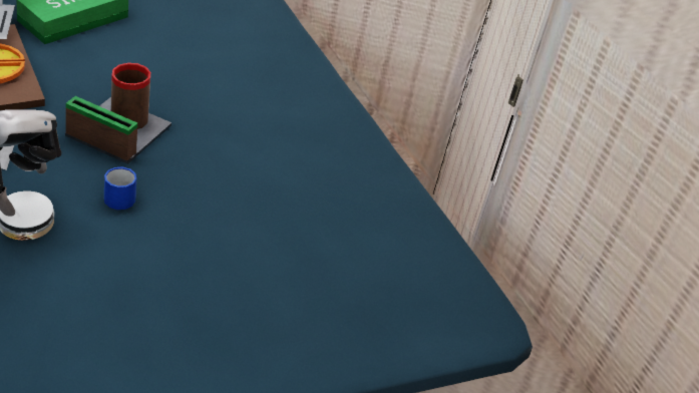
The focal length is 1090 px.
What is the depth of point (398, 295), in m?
1.444
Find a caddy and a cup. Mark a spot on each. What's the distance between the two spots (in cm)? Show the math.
Caddy: pixel (114, 127), depth ≈ 159.4 cm
Cup: pixel (114, 190), depth ≈ 151.4 cm
Difference across the image ≈ 8.6 cm
Depth difference = 159.4 − 151.4 = 8.0 cm
Total distance = √(difference across the image² + depth difference²) = √(8.6² + 8.0²) = 11.7 cm
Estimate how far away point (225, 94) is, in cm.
178.9
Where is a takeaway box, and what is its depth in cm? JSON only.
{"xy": [49, 7], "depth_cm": 187.7}
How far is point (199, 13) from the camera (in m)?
1.995
